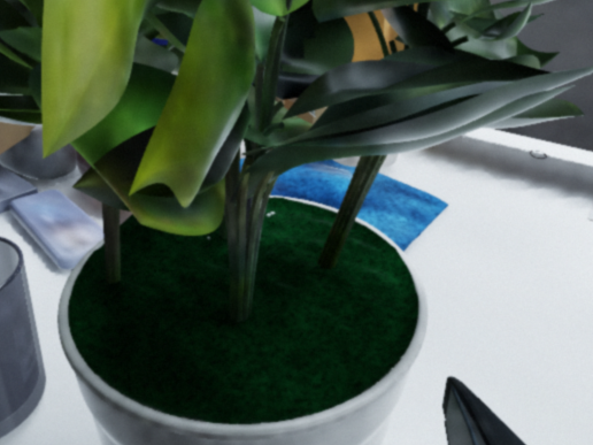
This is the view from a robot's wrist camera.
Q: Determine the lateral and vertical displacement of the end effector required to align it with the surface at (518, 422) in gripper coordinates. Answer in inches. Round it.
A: Shift 6 inches right and 8 inches down.
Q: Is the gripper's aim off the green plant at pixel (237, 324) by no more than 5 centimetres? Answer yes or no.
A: no
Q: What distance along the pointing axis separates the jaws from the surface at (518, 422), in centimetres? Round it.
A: About 16 centimetres, forward only.
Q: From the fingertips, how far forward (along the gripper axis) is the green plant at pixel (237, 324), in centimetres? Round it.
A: 9 centimetres in the pointing direction.
